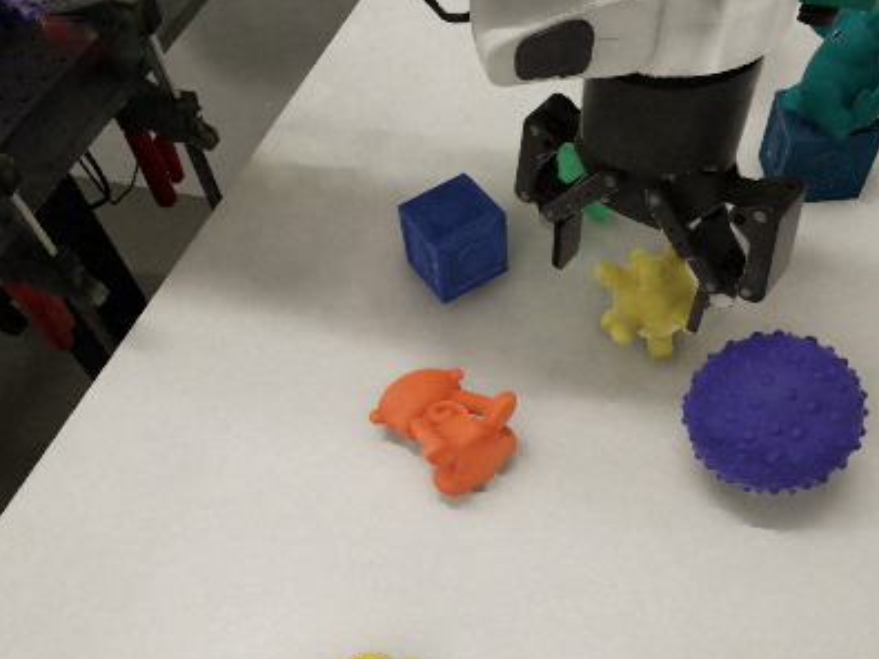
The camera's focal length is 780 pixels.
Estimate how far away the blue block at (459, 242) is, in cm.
53.4
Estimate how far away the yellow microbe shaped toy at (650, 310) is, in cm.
49.4
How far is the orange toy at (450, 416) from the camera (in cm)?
47.0
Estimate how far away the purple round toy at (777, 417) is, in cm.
38.8
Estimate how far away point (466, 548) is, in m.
0.446
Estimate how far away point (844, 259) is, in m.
0.506
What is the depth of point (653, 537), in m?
0.429
